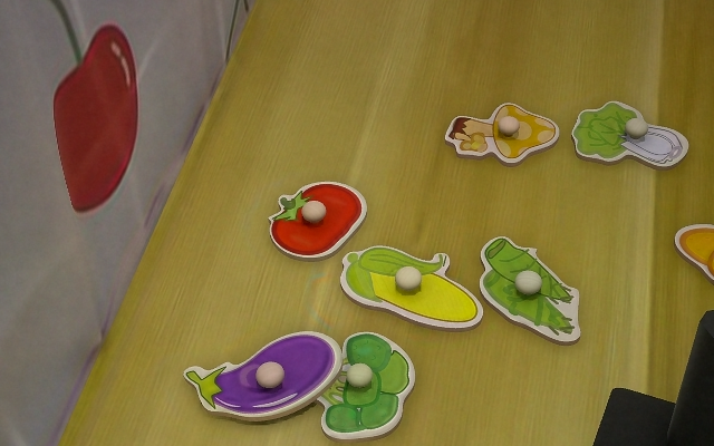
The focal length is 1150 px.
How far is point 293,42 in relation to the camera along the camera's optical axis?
0.757 metres

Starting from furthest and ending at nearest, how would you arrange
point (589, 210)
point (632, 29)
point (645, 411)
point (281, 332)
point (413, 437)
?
point (632, 29)
point (589, 210)
point (281, 332)
point (413, 437)
point (645, 411)

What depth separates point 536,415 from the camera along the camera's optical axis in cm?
55.2

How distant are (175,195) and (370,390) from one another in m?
0.181

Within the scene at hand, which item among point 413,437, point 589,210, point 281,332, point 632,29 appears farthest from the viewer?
point 632,29

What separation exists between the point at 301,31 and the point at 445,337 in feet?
0.888

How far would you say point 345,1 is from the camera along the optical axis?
0.786 meters

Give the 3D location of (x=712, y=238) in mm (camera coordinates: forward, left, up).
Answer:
(620, -192, -8)

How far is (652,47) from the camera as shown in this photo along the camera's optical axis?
739mm

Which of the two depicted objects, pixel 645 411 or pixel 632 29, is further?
pixel 632 29

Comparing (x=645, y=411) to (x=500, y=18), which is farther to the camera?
(x=500, y=18)

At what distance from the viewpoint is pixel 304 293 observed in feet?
2.000

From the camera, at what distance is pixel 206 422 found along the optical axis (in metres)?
0.557

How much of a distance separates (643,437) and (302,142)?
34.5cm

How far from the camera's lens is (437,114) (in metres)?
0.703

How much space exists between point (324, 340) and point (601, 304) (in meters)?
0.146

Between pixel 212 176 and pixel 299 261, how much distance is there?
8.7cm

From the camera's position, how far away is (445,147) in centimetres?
68.2

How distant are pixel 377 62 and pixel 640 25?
0.578 feet

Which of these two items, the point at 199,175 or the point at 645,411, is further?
the point at 199,175

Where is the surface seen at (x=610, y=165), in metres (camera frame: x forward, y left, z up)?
(0.666, -0.147, 0.033)

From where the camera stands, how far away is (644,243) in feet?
2.047

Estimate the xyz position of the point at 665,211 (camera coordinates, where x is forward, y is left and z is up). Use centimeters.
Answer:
(64.0, -17.2, 0.7)
